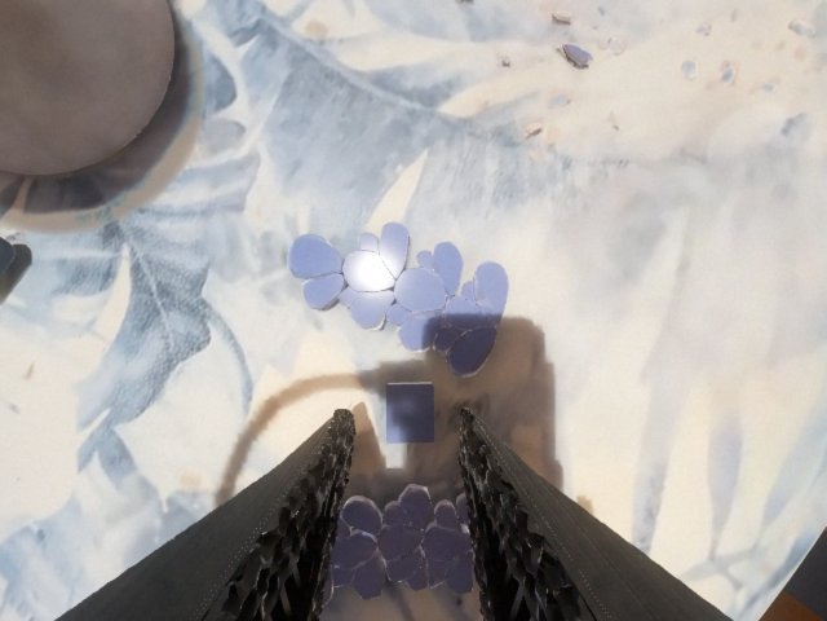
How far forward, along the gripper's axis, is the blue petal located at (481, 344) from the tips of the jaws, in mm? 17 mm.
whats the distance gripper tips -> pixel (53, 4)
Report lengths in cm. 15.7 cm.
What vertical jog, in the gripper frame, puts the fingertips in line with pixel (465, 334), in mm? 26 mm up.
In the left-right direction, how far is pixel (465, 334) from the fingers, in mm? 23 mm to the right.
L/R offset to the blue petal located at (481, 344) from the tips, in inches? 1.1 in to the right.
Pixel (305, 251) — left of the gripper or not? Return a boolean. True
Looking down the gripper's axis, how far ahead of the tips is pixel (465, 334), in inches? 0.7 in.
